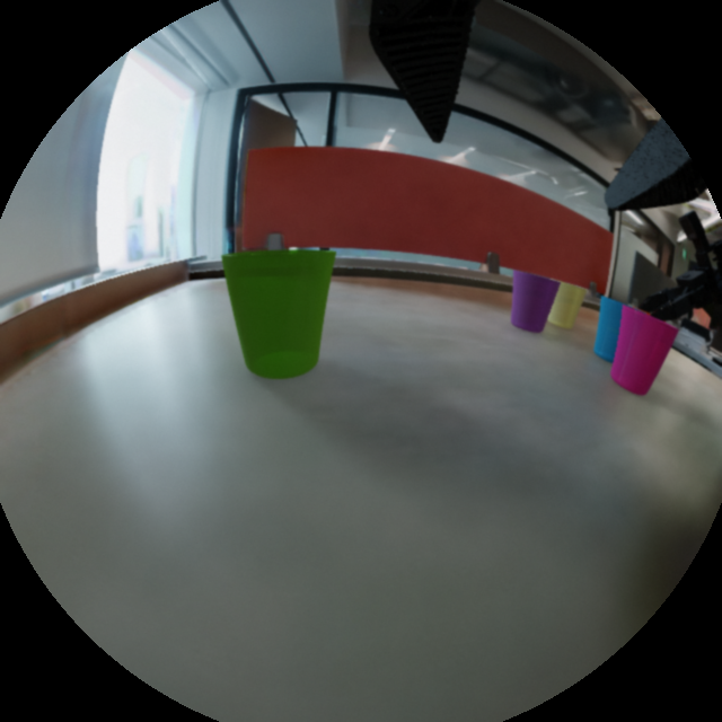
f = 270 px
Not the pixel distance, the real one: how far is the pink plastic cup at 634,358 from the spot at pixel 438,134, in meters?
0.286

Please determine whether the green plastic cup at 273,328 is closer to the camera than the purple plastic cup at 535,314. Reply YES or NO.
YES.

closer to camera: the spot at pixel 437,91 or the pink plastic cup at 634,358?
spot at pixel 437,91

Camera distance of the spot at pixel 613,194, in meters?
0.071

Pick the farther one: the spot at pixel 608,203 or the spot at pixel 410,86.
spot at pixel 608,203

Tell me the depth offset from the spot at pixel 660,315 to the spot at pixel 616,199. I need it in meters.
-0.163

